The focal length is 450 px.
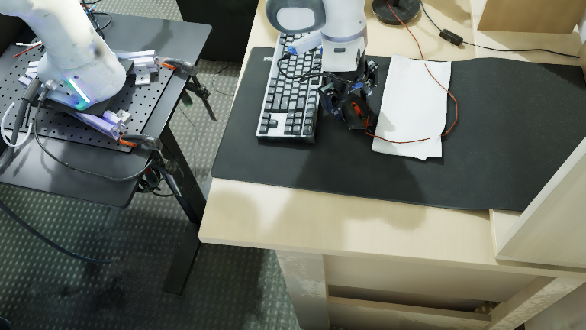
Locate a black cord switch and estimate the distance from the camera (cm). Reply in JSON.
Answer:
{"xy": [444, 33], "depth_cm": 112.1}

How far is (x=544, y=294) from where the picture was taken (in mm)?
936

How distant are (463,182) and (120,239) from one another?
1364 mm

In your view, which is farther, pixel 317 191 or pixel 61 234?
pixel 61 234

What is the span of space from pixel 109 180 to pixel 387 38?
768 mm

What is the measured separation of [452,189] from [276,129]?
0.39 m

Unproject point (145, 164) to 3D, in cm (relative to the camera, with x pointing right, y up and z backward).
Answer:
(-34.4, 0.1, -103.9)

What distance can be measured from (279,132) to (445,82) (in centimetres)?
40.8

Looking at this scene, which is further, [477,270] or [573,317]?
[573,317]

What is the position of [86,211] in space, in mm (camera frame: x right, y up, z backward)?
(-852, -191, -1842)

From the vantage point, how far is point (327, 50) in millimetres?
824

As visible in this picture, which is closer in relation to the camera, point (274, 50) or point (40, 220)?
point (274, 50)

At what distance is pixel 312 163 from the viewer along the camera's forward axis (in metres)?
0.97

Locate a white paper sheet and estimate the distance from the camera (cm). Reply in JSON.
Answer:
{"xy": [417, 92], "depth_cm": 104.3}

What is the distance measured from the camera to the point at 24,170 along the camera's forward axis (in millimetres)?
1052

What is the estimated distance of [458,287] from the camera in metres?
1.06

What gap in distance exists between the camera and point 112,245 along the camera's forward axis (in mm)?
1752

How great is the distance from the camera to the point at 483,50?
1.08 meters

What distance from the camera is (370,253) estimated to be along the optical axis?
0.85 meters
